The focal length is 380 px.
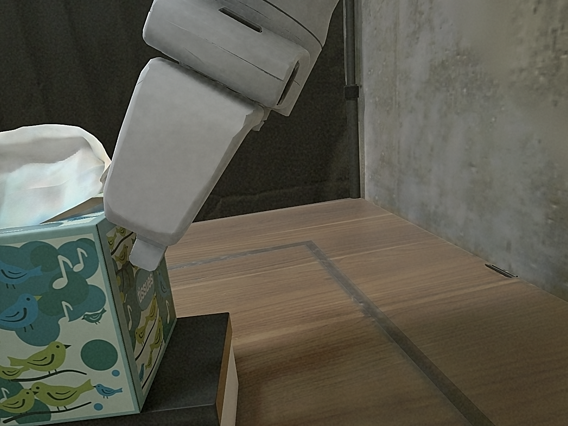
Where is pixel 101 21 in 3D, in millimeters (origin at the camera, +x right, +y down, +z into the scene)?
(-372, -390, 767)

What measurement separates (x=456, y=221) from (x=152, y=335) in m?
0.55

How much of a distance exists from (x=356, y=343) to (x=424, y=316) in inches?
3.93

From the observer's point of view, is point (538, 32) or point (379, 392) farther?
point (538, 32)

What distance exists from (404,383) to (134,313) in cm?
25.8

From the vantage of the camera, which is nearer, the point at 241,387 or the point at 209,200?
the point at 241,387

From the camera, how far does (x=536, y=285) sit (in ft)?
1.66

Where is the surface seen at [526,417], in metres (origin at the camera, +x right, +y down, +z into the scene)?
(0.200, 0.169, 0.311)

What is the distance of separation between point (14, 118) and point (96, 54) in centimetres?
21.5

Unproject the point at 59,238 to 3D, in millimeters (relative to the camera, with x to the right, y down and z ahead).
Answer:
(-126, 15, 211)

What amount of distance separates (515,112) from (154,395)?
20.93 inches

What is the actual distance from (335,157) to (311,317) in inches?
22.73

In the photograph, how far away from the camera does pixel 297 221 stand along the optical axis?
85.4cm

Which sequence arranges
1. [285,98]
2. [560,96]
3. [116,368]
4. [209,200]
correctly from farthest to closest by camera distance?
[209,200] > [560,96] > [116,368] > [285,98]

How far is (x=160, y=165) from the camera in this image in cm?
15.6

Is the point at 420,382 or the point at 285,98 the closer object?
the point at 285,98

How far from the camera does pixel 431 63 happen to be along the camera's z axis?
25.87 inches

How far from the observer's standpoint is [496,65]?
52.0 centimetres

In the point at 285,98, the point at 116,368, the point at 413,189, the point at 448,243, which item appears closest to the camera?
the point at 285,98

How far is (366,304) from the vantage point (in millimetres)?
496

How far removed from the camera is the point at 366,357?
1.306 feet

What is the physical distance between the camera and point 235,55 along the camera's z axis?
0.510ft

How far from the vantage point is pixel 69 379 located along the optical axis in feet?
0.77
